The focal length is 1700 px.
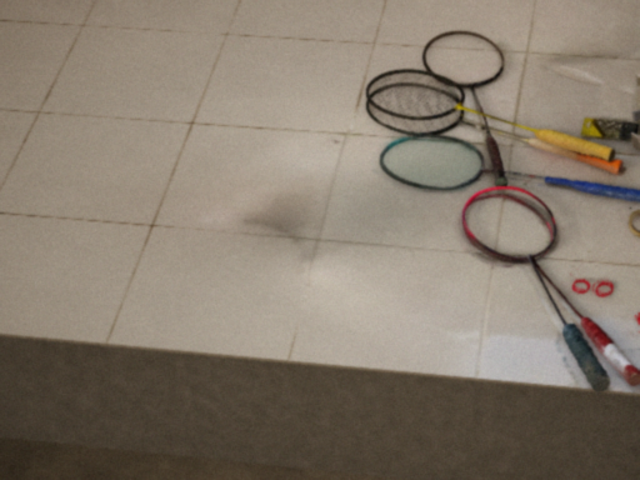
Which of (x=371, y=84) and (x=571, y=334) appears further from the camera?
(x=371, y=84)

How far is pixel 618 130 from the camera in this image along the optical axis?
409.4cm

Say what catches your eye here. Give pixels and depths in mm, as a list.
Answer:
- yellow grip racket (578, 143): 3995 mm
- orange grip racket (599, 163): 3998 mm
- blue grip racket (399, 158): 4067 mm
- drill bit case (620, 130): 4094 mm

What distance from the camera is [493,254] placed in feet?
12.391

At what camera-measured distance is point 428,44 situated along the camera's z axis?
440.9cm

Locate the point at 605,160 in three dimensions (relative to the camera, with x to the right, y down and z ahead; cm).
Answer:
(66.7, -18.5, 396.9)

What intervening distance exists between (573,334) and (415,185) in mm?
621

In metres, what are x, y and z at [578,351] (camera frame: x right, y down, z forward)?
(0.532, 0.230, 3.503)

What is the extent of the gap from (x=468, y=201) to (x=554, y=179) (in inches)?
8.50

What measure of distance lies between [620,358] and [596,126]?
81.7cm

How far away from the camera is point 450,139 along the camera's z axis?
410.5 centimetres

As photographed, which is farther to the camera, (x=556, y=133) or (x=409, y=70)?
(x=409, y=70)

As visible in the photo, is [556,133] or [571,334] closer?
[571,334]

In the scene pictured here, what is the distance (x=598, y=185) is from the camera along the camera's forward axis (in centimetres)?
391.6

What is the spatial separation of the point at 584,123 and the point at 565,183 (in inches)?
9.98

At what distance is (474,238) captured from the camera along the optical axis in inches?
149.68

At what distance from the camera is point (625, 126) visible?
410.1 centimetres

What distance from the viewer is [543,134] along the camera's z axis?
404.2cm
